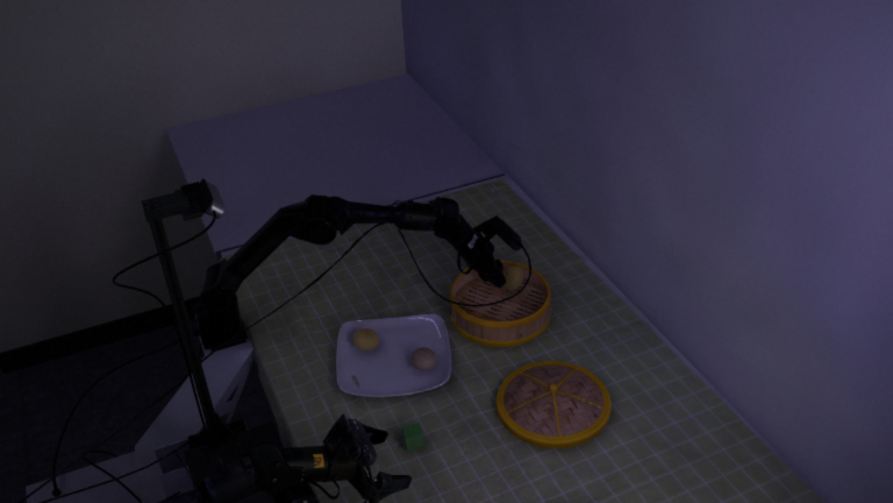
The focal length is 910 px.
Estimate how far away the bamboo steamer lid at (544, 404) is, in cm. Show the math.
Actual size ≈ 22.0 cm
Edges: (496, 404), (611, 404)
Size in the image = 611 - 496 = 115 px
Depth = focal length · actual size / size in the image = 910 · 22.0 / 115 = 174.1 cm
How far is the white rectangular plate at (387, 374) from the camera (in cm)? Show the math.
Actual size ≈ 24.0 cm
Edges: (336, 361), (451, 351)
Size in the image = √((451 - 336)² + (361 - 351)²) = 115 px
Depth = focal length · actual size / size in the image = 910 · 24.0 / 115 = 189.9 cm
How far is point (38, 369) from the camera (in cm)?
305.3
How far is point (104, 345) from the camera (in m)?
3.140
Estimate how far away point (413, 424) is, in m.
1.717
